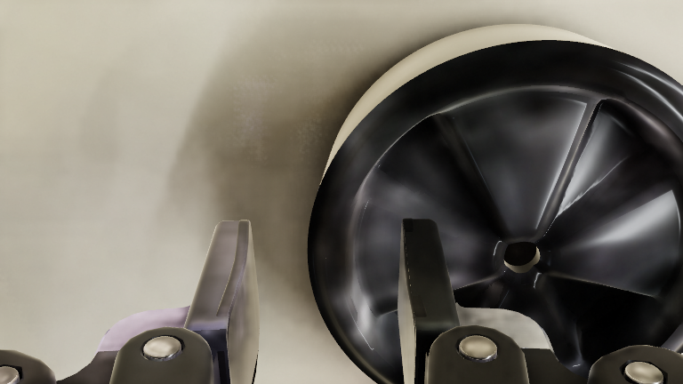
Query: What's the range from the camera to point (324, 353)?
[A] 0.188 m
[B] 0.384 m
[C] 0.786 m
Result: A
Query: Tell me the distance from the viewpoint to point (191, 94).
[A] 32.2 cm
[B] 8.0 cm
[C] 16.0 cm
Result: C
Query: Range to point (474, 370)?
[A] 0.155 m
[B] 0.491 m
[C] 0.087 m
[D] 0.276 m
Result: C
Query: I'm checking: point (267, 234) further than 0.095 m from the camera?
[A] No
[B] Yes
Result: B
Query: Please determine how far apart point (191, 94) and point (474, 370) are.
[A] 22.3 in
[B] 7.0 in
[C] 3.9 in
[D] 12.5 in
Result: C
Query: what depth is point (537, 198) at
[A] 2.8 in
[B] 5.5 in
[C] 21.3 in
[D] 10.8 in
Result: B
